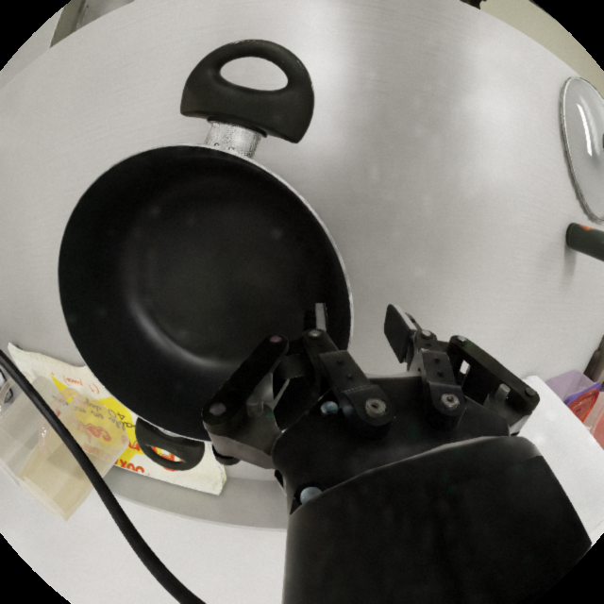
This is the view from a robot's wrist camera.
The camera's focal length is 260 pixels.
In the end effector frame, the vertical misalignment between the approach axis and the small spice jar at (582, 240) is 2.9 inches up.
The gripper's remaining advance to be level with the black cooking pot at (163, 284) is 3.5 inches.
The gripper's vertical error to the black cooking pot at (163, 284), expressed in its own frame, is 0.4 inches down.
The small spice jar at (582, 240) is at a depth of 7.7 inches.
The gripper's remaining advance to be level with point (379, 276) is 3.8 inches.
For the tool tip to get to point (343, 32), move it 0.2 inches to the right, 10.1 inches up and 4.0 inches forward.
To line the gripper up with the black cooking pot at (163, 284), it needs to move 7.4 inches to the left.
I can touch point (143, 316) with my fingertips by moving 8.7 inches to the left, 1.9 inches down and 3.2 inches forward.
